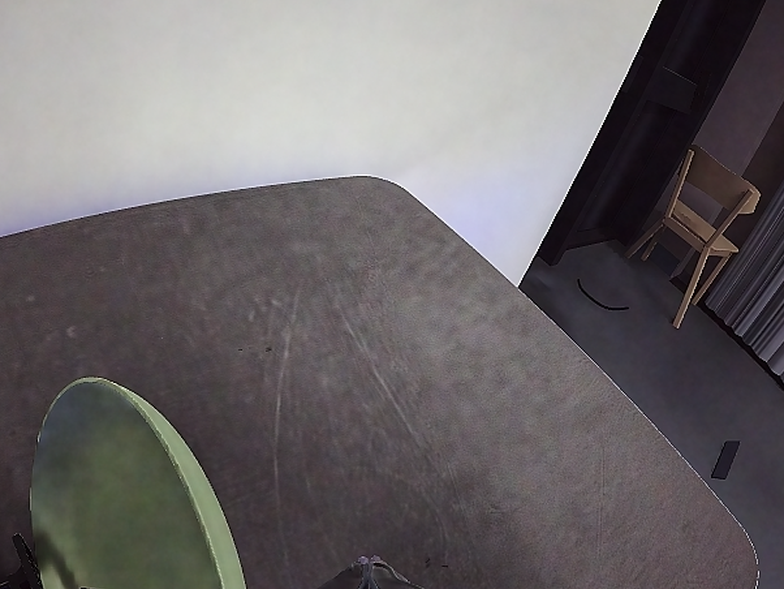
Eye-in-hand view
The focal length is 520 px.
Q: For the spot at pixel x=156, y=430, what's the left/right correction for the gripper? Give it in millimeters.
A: 82 millimeters left.
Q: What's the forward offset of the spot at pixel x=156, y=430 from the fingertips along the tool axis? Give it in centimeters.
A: 6.7 centimeters.
